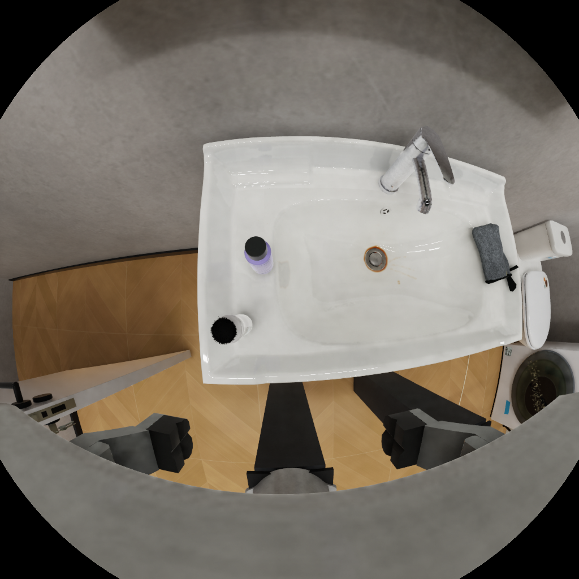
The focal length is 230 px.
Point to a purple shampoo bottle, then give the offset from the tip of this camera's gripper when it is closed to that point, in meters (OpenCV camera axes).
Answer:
(259, 269), offset (-0.047, -0.091, 0.296)

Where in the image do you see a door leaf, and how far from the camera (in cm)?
[87,390], 38.4 cm

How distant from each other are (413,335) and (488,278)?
265 mm

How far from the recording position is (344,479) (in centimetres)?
106.8

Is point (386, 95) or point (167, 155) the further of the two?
point (167, 155)

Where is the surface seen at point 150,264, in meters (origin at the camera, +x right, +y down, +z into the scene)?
(-0.798, -0.145, 1.160)

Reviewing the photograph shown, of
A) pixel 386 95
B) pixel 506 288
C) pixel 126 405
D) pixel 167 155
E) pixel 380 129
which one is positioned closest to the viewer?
pixel 386 95

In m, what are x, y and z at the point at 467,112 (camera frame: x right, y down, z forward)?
(0.338, -0.336, 0.250)

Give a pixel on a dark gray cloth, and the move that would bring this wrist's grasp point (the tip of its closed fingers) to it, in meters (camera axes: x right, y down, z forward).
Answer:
(492,262), offset (0.506, -0.126, 0.338)

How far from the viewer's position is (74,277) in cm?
113.6

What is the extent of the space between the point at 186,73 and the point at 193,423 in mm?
1442

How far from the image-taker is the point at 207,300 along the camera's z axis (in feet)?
1.274

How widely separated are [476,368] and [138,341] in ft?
7.119

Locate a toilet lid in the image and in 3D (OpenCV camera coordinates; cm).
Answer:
[535, 280], at (139.5, -5.3, 77.3)

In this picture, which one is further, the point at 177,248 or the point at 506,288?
the point at 177,248

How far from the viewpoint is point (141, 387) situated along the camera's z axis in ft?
3.581

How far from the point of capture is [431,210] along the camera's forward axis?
467 millimetres

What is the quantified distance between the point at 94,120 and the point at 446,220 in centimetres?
81.0

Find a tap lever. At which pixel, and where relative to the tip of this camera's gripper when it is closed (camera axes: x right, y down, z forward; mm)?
(423,139), offset (213, -295, 191)

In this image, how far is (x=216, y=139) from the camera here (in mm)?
377

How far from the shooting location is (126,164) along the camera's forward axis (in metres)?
0.384

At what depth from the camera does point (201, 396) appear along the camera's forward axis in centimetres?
110.2
